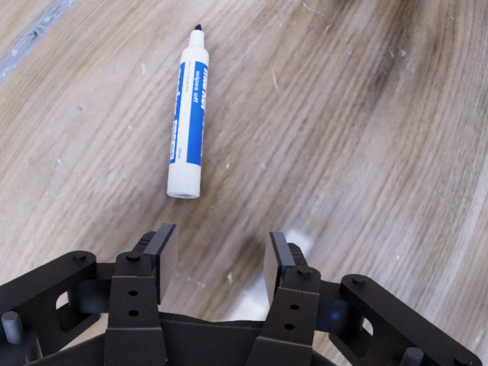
Input: sideways move needed to align with the point at x=257, y=7?
A: 2.2 cm to the right B: 2.2 cm to the left
Output: A
Input: Camera frame question: should the TCP go up or down to point at the point at x=272, y=185?
A: down B: up
Output: B
Input: Advance the TCP 2 cm along its approach direction: would it remain short of the point at x=272, y=185?
A: No B: Yes
Output: B
Input: from the fingertips, is the point at x=230, y=76 under 20 cm away
A: Yes B: No
Output: A
Input: Looking at the image, how far left or right of the fingertips is the point at x=272, y=185?
A: 2.8 cm to the left B: 2.8 cm to the right
Output: B
Input: To center the gripper's aim on the point at x=257, y=7, which vertical direction in the camera picture?
A: up B: down
Output: A
